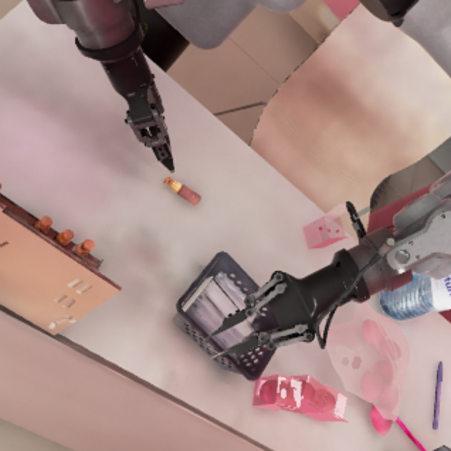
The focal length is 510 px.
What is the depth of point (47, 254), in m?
0.452
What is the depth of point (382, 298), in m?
1.002
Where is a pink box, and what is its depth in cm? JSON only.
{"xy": [284, 394], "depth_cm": 72.8}
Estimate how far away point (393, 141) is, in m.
1.613
